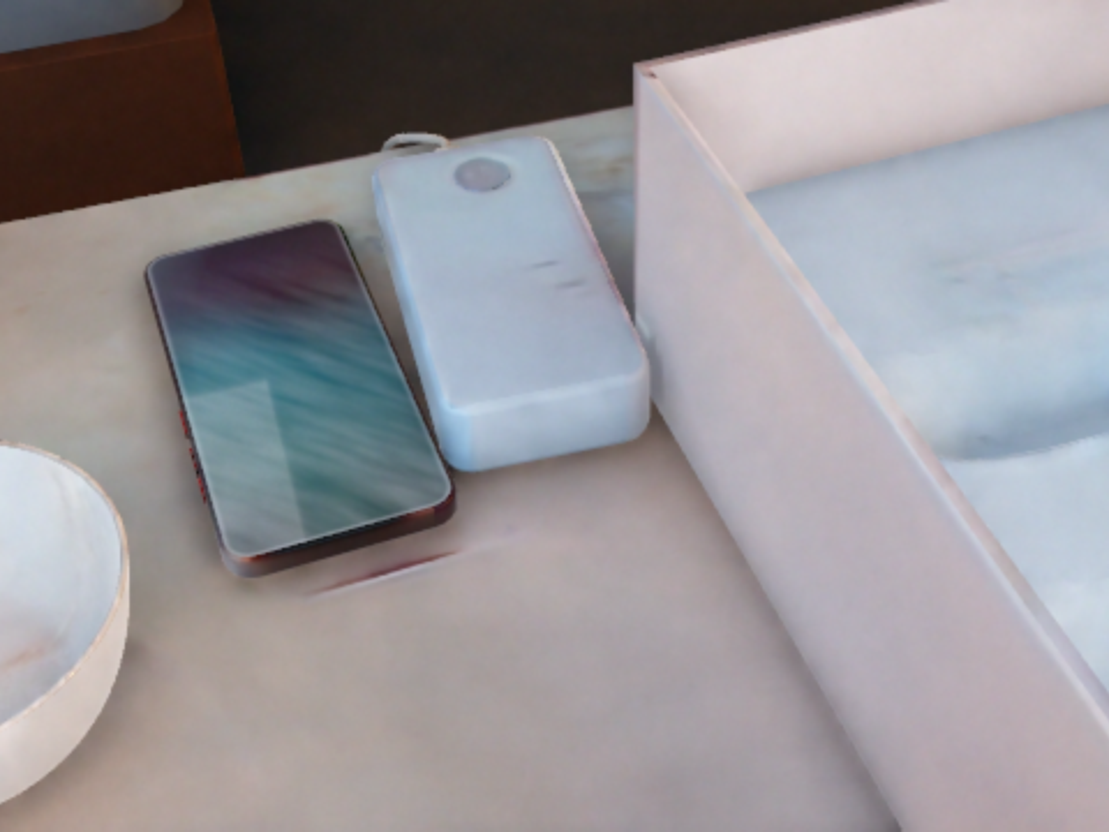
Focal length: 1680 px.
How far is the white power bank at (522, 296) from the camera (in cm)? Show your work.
Physical size ≈ 7.3 cm
Opposite edges: (406, 329), (609, 272)
Size in pixels = √((609 − 406)² + (329 − 272)²) = 211 px
Distance from the camera = focal length × physical size ÷ size in pixels = 1680 × 7.3 ÷ 211 = 58.1 cm
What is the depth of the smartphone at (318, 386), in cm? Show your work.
Physical size ≈ 7.7 cm
Opposite edges: (182, 424), (401, 363)
Size in pixels = √((401 − 182)² + (424 − 363)²) = 227 px
Distance from the camera = focal length × physical size ÷ size in pixels = 1680 × 7.7 ÷ 227 = 57.0 cm
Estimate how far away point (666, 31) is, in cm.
216.0
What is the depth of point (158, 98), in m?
1.71
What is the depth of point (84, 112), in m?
1.70
